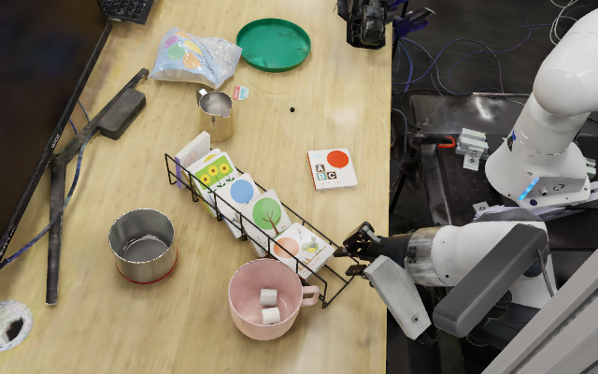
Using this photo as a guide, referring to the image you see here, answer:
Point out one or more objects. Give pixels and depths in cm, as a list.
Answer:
- blue plastic bag (212, 59): 140.1 cm
- pink mug (289, 286): 109.4 cm
- metal pitcher (220, 101): 132.4 cm
- green plate (281, 42): 153.0 cm
- white abc book (334, 167): 129.6 cm
- silver metal pot (138, 244): 115.2 cm

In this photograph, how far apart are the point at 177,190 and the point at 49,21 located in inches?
15.78

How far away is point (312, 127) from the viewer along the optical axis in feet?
4.509

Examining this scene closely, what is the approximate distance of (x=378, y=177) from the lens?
1307mm

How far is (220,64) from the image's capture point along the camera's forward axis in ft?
4.649

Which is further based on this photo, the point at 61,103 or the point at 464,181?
the point at 464,181

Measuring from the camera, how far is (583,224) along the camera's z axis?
1316 millimetres

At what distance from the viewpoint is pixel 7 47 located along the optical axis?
104.5 centimetres

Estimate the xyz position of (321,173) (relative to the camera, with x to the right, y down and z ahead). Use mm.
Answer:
(48, -28, 1284)

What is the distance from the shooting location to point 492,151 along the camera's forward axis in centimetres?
136.4

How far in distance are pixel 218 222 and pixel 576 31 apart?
2.401 feet

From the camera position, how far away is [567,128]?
1127mm

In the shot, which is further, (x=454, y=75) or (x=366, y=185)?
(x=454, y=75)

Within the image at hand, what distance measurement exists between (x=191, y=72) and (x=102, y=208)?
36.6 centimetres

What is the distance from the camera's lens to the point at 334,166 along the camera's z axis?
129.7cm

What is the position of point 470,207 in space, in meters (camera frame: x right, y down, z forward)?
(0.370, 0.043, 1.324)

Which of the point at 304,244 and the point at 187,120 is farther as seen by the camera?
the point at 187,120

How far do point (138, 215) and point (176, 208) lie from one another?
0.112 metres
